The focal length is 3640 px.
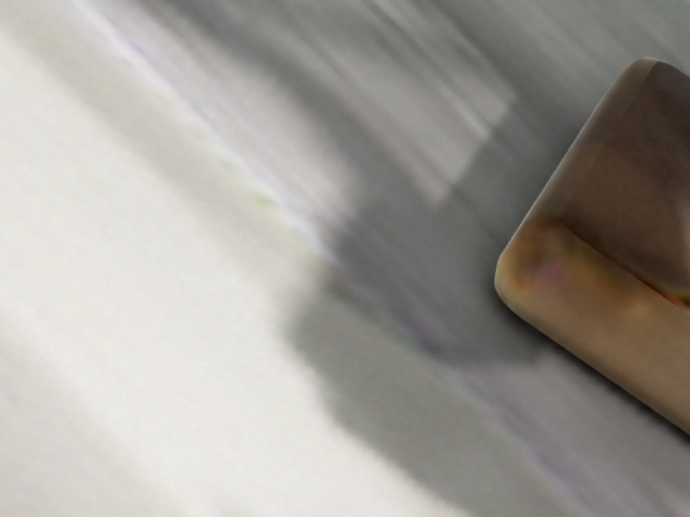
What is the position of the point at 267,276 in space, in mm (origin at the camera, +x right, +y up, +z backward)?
(-8, -2, -385)

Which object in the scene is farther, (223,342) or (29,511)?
(223,342)

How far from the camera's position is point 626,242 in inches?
16.05

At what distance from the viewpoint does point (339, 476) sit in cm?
36.3

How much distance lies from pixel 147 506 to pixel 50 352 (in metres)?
0.021

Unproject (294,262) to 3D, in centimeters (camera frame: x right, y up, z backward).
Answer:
(-0.5, 0.0, -39.1)

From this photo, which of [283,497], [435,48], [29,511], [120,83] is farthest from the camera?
[435,48]

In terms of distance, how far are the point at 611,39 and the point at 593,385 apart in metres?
0.087

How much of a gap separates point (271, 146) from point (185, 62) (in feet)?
0.047

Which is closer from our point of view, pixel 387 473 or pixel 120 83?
pixel 387 473

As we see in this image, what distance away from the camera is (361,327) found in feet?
1.272

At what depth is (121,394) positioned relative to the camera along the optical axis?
0.353 metres

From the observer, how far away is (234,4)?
430 mm

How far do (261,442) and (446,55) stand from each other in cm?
10.2

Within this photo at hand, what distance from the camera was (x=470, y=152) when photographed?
0.433 meters

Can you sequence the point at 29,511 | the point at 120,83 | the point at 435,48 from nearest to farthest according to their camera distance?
the point at 29,511 < the point at 120,83 < the point at 435,48

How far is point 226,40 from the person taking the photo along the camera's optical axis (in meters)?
0.421

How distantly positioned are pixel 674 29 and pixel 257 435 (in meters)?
0.152

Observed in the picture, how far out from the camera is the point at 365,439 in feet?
1.216

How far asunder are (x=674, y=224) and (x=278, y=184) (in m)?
0.048

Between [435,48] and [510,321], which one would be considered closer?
[510,321]

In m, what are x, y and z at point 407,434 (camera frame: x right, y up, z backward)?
(0.006, -0.018, -0.376)

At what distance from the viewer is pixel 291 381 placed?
0.372 meters
